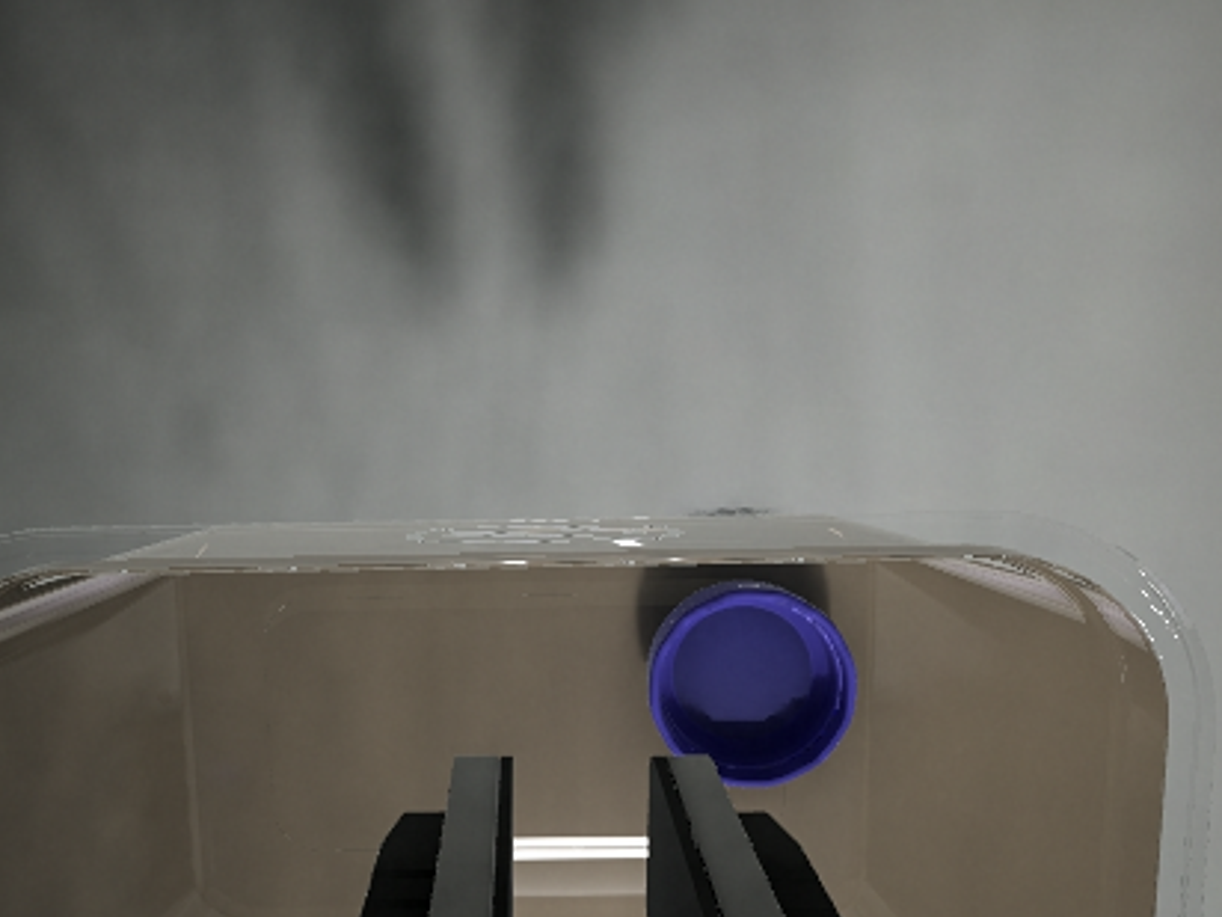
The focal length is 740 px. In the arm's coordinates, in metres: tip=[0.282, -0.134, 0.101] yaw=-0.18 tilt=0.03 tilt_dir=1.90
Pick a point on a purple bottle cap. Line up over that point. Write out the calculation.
Purple bottle cap: pixel (763, 695)
Spot straight below the gripper: (556, 627)
Gap right in the image ≈ 0.042 m
Gap up in the image ≈ -0.014 m
Image right, in the arm's axes = (cos(yaw), sin(yaw)) = (cos(-0.18), sin(-0.18)) = (0.984, -0.179)
Image up, in the arm's axes = (-sin(yaw), cos(yaw)) = (0.179, 0.984)
Move = gap right × image right + gap up × image up = 0.042 × (0.984, -0.179) + (-0.014) × (0.179, 0.984) = (0.039, -0.021) m
Target = tip + move = (0.282, -0.134) + (0.039, -0.021) = (0.321, -0.155) m
Length of the move = √(0.039² + (-0.021)²) = 0.044 m
Lined up before the move (within 0.02 m)? 0.044 ≥ 0.02, so no
